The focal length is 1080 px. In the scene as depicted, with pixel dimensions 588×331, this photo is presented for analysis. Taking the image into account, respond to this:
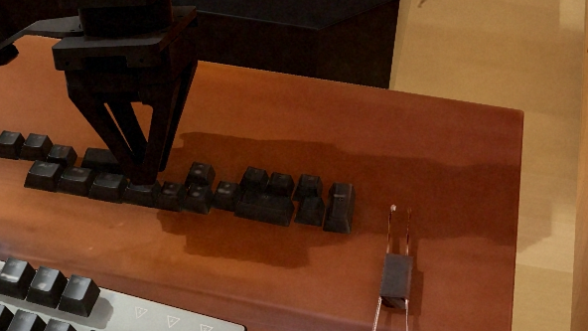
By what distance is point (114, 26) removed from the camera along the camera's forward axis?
644 millimetres

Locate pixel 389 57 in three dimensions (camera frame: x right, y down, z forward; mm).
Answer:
(88, -99, 985)

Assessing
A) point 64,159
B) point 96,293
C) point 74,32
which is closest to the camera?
point 96,293

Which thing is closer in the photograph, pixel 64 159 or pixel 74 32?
pixel 74 32

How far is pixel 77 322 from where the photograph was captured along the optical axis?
60.4 cm

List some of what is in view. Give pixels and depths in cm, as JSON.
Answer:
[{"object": "long black keycap", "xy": [339, 202], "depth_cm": 70.9}]

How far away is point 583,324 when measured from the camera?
0.797 m

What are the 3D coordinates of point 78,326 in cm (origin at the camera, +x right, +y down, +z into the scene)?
(-12.0, 9.0, 60.3)

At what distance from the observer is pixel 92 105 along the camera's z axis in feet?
2.170

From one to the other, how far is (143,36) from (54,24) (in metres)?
0.072

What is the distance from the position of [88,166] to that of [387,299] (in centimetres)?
22.4

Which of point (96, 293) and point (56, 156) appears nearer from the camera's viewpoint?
point (96, 293)

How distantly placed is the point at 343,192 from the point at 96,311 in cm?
19.1

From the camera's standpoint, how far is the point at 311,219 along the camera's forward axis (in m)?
0.704

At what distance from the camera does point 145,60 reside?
2.047 ft

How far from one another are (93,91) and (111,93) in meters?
0.012

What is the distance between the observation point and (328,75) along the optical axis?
0.949 metres

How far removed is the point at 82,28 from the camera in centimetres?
65.9
